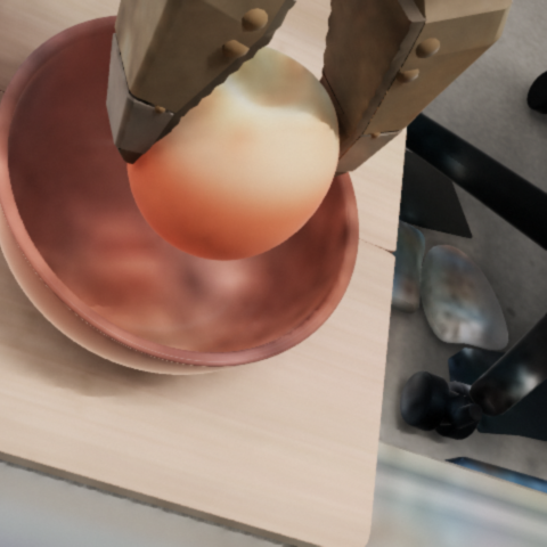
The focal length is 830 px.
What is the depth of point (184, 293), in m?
0.355
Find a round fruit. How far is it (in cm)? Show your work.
Location: (255, 178)
Edges: (163, 239), (329, 96)
Apparent size = sqrt((329 - 163)**2 + (239 - 96)**2) = 219 px
Real size ~ 7.1 cm
Distance = focal length * real size / apparent size = 830 * 7.1 / 219 = 26.9 cm
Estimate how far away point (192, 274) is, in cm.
36.0
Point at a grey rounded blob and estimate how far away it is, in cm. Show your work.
Location: (447, 299)
Edges: (441, 245), (474, 346)
Apparent size = sqrt((474 - 441)**2 + (346 - 245)**2) = 106 px
Real size ~ 12.9 cm
Distance = focal length * real size / apparent size = 830 * 12.9 / 106 = 101.0 cm
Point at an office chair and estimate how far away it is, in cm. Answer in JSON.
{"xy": [426, 411], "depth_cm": 88.6}
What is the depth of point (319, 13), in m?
0.457
